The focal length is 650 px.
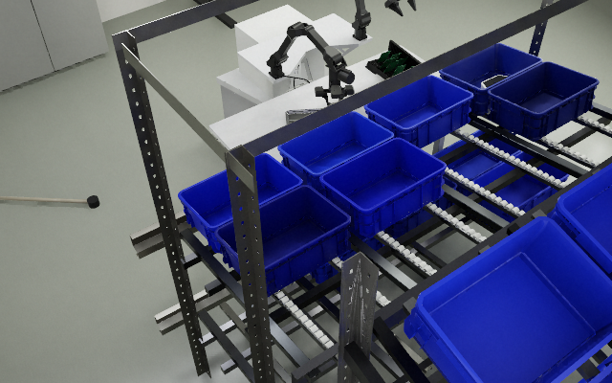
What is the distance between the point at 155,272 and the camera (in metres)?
3.568

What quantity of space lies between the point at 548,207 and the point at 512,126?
1.213m

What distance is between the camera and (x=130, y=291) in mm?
3477

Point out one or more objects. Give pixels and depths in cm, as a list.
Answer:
- crate (349,186): 263.0 cm

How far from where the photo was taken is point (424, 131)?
281.6cm

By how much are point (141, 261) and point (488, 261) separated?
8.370ft

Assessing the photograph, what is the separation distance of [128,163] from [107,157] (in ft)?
0.529

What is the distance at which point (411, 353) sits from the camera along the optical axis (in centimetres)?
268.4

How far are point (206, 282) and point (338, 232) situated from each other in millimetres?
1428

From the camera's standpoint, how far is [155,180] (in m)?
2.217

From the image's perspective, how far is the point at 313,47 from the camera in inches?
140.81

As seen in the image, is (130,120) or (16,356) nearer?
(16,356)

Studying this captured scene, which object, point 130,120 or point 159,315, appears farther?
point 130,120

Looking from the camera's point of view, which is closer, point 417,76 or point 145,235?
point 417,76

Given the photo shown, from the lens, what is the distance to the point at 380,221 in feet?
7.905

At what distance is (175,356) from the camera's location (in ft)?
10.470

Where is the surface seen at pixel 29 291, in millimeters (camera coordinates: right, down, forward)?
(-1492, 538, 3486)

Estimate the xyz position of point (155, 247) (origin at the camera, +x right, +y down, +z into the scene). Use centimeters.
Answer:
(-61.3, 22.8, 263.3)
